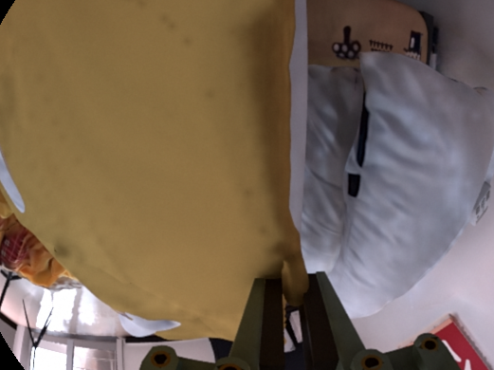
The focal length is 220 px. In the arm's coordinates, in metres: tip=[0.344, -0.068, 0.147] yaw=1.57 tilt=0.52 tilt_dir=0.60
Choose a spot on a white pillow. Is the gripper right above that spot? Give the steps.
White pillow: at (400, 209)
Spot straight below the gripper: (239, 162)
Offset right in the image ≈ 0.210 m
Offset up in the image ≈ -0.093 m
Image right, in the arm's axes = (cos(yaw), sin(yaw)) = (cos(1.57), sin(1.57)) = (0.001, 1.000)
Image up, in the arm's axes = (-sin(yaw), cos(yaw)) = (-1.000, 0.001)
Move = offset right * image right + offset up * image up = 0.210 * (0.001, 1.000) + (-0.093) * (-1.000, 0.001) = (0.093, 0.210) m
Target = tip + move = (0.344, -0.068) + (0.093, 0.210) = (0.437, 0.142) m
Length of the move = sqrt(0.093^2 + 0.210^2) = 0.230 m
Lined up (within 0.02 m)? 0.230 >= 0.02, so no
